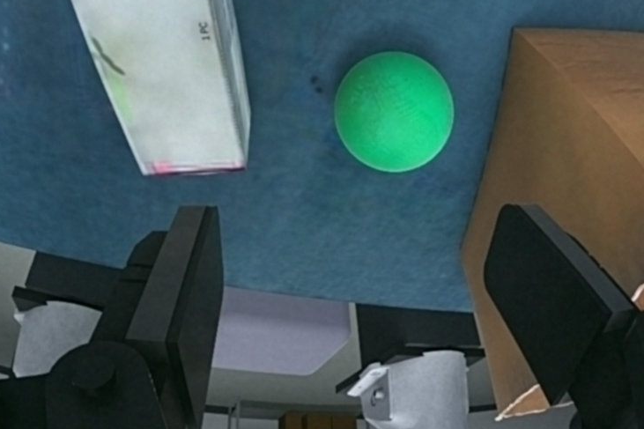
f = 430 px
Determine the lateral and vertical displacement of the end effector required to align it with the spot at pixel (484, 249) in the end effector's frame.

Just 13.9 cm to the right and 12.5 cm down.

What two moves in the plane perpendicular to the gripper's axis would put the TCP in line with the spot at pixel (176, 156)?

The in-plane displacement from the gripper axis to the spot at pixel (176, 156) amounts to 7.1 cm to the left and 3.5 cm down.

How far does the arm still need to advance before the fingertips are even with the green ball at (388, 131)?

11.3 cm forward.

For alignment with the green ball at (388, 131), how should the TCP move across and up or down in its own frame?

The sideways and vertical offset from the gripper's axis to the green ball at (388, 131) is 3.3 cm to the right and 1.3 cm down.

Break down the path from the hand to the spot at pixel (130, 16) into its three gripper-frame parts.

Should be 7.8 cm to the left, 4.0 cm up and 10.7 cm forward.

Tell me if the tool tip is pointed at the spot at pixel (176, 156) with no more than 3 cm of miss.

No.

